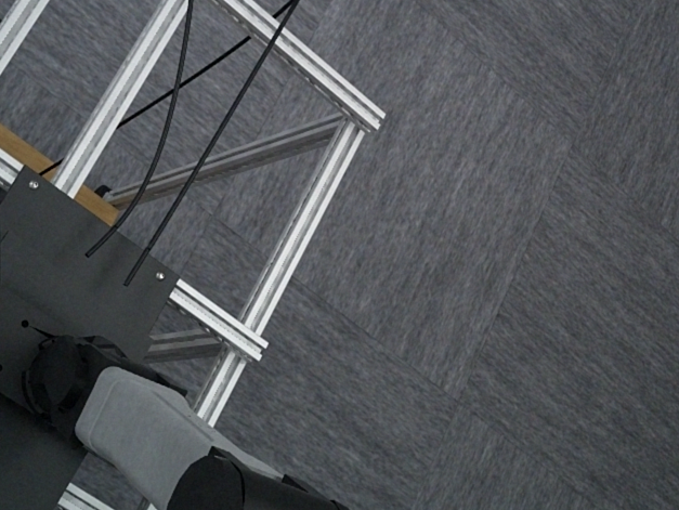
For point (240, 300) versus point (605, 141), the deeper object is point (605, 141).
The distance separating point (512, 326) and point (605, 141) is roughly 0.39 metres.
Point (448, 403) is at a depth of 2.16 metres.
